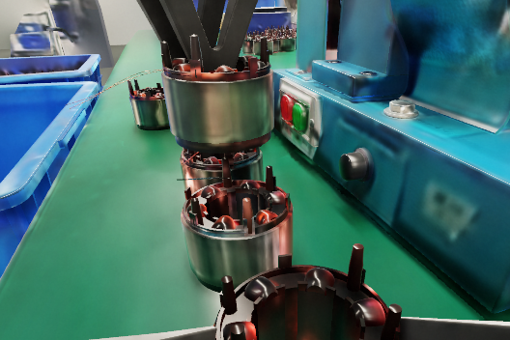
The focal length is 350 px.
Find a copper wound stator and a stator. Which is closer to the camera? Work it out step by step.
Copper wound stator: pixel (240, 122), depth ≈ 14.7 cm
Stator: pixel (275, 306), depth ≈ 10.5 cm
Compare the depths: 10.5 < 14.7
Closer: stator
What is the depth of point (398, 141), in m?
0.173
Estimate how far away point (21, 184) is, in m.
0.237
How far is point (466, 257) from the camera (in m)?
0.143
